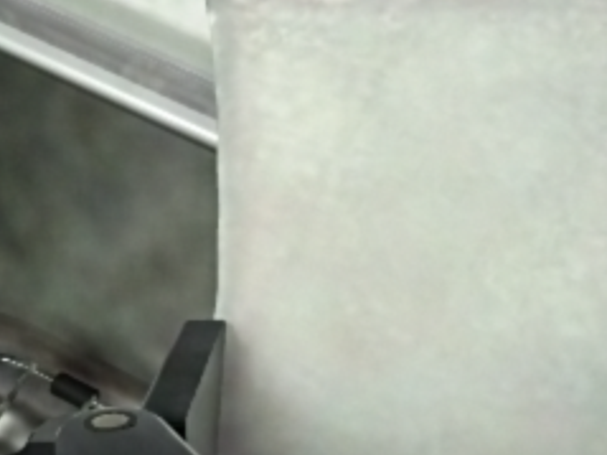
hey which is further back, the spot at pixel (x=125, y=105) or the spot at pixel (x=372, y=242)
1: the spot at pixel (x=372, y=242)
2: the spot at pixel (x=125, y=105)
2

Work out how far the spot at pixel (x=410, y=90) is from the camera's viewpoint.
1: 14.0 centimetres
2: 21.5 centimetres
2

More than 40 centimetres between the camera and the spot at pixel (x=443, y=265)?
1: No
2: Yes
1

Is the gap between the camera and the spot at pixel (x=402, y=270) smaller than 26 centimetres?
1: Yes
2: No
1

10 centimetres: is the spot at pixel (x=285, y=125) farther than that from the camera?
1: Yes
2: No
1

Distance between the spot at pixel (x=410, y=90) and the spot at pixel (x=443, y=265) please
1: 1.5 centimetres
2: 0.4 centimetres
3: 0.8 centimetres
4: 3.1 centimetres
4

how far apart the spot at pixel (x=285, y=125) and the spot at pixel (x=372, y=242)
2.4 centimetres

